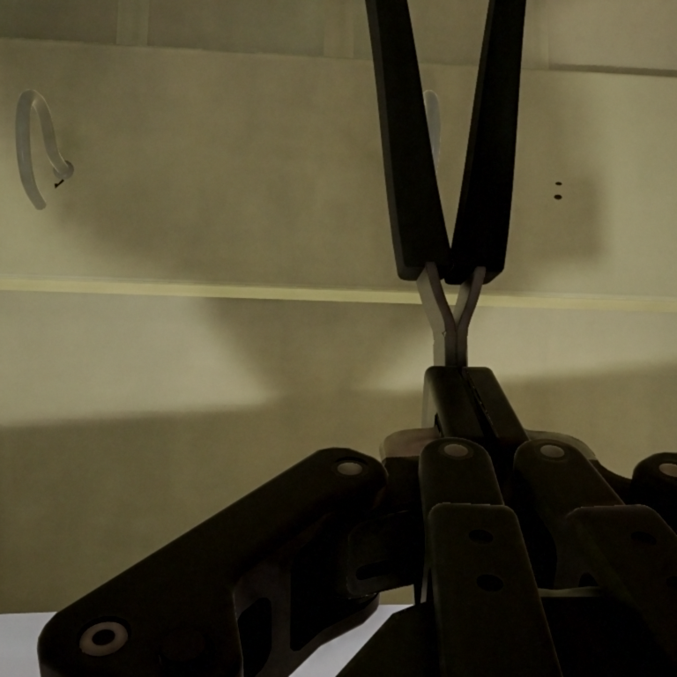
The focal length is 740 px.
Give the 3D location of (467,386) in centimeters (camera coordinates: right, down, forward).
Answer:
(2.7, 1.0, 15.5)

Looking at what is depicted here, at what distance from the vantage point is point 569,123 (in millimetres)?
289

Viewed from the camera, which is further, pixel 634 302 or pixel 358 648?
pixel 634 302

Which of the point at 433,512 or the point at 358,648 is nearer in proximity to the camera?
the point at 433,512

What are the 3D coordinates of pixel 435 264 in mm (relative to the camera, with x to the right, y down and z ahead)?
(22, -17, 170)

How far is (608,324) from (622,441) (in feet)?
0.155

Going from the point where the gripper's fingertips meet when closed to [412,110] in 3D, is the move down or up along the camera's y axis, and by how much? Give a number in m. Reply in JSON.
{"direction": "up", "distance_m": 0.069}

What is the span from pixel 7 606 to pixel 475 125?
23.3cm

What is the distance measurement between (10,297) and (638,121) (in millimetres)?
253

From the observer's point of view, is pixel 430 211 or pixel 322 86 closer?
pixel 430 211

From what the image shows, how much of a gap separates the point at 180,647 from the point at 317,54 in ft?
0.899

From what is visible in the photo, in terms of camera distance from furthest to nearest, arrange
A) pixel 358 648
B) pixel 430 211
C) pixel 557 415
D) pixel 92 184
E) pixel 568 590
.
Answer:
pixel 557 415 → pixel 92 184 → pixel 358 648 → pixel 430 211 → pixel 568 590

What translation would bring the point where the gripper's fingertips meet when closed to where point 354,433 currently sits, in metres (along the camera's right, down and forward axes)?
(-0.020, 0.021, 0.117)

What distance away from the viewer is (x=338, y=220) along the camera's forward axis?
0.906 ft

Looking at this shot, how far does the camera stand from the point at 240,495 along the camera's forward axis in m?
0.283

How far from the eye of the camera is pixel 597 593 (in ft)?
0.322

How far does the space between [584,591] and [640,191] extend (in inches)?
8.89

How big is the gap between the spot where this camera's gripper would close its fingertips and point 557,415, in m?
0.140

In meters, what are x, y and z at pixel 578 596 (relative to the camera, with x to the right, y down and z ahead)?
(0.032, 0.034, 0.098)

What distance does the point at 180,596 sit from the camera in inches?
3.56

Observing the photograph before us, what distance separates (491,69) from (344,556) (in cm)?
12.0

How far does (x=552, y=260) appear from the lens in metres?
0.281

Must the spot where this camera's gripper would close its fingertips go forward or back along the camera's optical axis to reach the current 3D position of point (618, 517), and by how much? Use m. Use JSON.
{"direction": "back", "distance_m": 0.071}

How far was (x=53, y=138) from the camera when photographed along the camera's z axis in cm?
25.2

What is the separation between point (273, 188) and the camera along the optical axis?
0.905 feet

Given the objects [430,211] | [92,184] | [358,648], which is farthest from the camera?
[92,184]

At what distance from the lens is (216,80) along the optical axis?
280 millimetres
